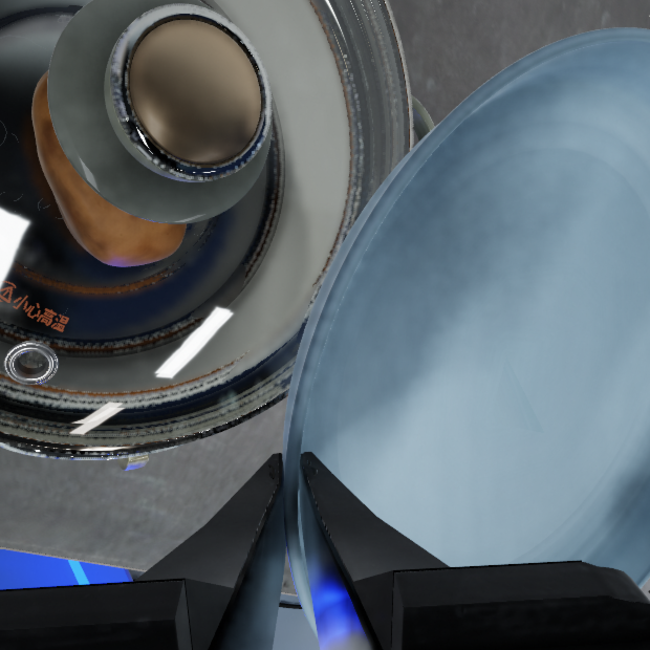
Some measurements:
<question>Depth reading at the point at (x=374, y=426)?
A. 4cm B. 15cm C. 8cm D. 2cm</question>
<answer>B</answer>
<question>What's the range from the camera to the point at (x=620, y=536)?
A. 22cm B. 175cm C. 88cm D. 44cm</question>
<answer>A</answer>
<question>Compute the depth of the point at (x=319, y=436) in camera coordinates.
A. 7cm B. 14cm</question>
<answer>B</answer>
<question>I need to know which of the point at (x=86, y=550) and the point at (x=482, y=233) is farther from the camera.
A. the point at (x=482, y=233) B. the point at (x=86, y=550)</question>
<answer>B</answer>
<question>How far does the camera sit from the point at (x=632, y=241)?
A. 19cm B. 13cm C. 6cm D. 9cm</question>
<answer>A</answer>
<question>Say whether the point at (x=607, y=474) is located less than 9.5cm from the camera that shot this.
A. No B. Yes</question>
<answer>A</answer>
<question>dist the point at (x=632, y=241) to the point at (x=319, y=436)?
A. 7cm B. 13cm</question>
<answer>B</answer>
